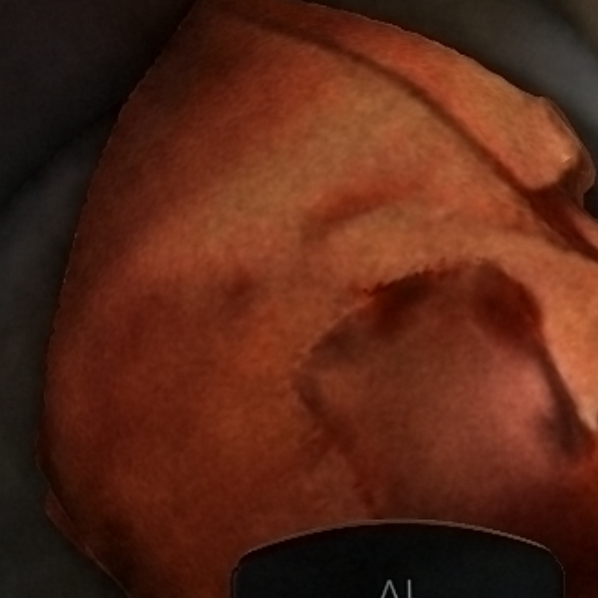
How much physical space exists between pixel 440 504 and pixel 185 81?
0.418 feet

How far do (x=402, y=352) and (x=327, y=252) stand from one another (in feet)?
0.090

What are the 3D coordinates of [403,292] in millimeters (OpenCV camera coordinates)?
(22, -2, 123)

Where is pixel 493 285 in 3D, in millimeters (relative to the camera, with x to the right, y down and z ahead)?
(41, -4, 119)

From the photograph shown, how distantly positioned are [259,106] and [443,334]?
7.0 centimetres

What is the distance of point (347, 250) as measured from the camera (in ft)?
0.405

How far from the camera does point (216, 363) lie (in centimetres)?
12.8

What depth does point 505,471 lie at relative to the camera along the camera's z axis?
11.8cm

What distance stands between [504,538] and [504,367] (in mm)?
53

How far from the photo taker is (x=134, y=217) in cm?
14.0

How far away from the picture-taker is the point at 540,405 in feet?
0.381

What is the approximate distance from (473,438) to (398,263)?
0.043 m

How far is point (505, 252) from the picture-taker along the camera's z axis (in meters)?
0.117

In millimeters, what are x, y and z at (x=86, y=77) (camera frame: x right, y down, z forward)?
(-65, -69, 162)

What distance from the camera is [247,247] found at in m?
0.128

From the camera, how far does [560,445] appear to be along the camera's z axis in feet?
0.370

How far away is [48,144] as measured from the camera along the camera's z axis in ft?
0.572

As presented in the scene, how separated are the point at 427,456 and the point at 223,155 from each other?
3.34 inches
